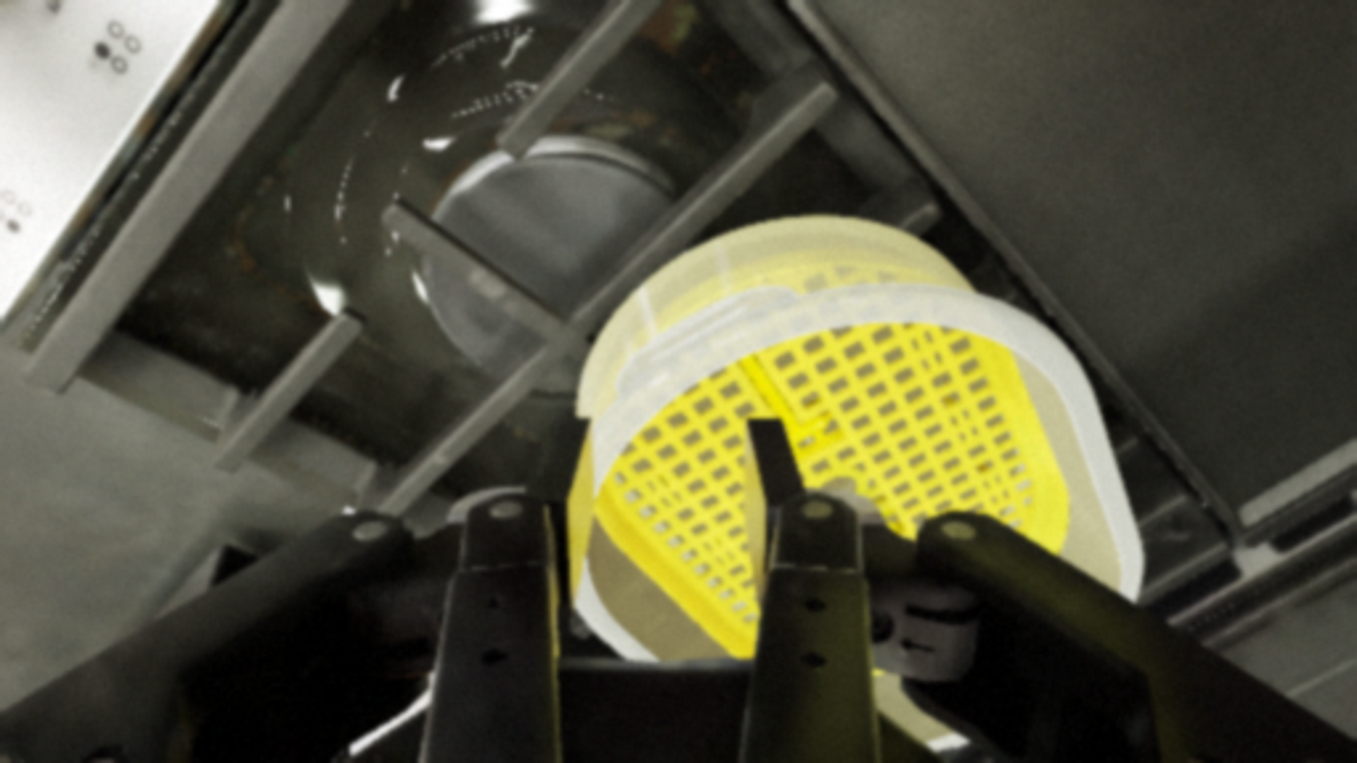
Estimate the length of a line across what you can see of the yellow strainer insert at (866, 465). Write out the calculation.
Real size ~ 16.4 cm
Edge pixels: (620, 548), (1033, 409)
Apparent size = sqrt((1033 - 620)**2 + (548 - 409)**2) = 436 px
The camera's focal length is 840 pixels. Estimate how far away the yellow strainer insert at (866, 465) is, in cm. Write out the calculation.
Distance = focal length * real size / apparent size = 840 * 16.4 / 436 = 31.6 cm
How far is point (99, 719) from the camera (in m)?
0.080
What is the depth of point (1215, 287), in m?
0.331
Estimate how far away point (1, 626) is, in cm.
47.3
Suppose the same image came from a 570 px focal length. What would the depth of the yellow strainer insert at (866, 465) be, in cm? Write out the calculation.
Distance = focal length * real size / apparent size = 570 * 16.4 / 436 = 21.4 cm
